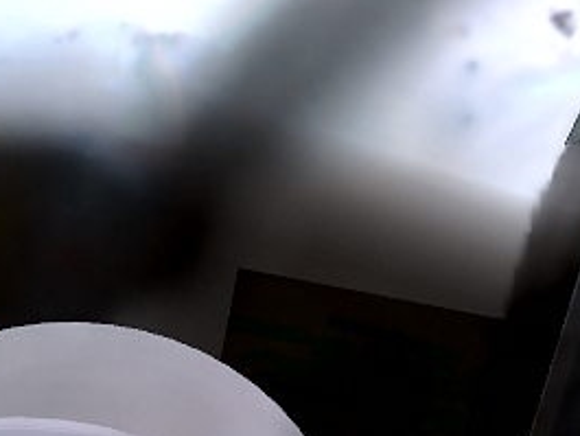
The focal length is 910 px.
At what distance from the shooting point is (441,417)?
53.8 centimetres

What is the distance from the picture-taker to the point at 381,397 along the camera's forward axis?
1.758 feet

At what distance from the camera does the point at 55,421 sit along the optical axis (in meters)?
0.13

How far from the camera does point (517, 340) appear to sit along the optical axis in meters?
0.53

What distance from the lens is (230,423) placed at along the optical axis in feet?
0.49

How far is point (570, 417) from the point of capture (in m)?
0.45

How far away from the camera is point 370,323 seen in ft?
1.73

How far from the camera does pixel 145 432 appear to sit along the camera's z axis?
130 millimetres

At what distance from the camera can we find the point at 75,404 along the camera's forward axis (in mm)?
133
